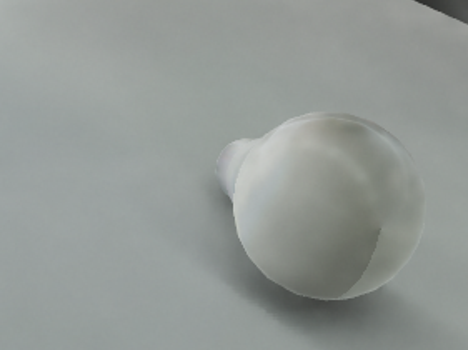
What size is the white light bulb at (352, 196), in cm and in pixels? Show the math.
Actual size: about 6.3 cm
Opposite edges: (240, 239), (419, 171)
Size in the image = sqrt((419 - 240)^2 + (239 - 171)^2) = 191 px
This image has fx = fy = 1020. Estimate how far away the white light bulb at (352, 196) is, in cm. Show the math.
Distance from the camera = focal length * actual size / size in the image = 1020 * 6.3 / 191 = 33.6 cm
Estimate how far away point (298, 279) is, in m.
0.34
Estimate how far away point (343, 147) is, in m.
0.33
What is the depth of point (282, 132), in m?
0.35
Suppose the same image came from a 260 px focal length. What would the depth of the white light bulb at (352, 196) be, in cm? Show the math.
Distance from the camera = focal length * actual size / size in the image = 260 * 6.3 / 191 = 8.6 cm
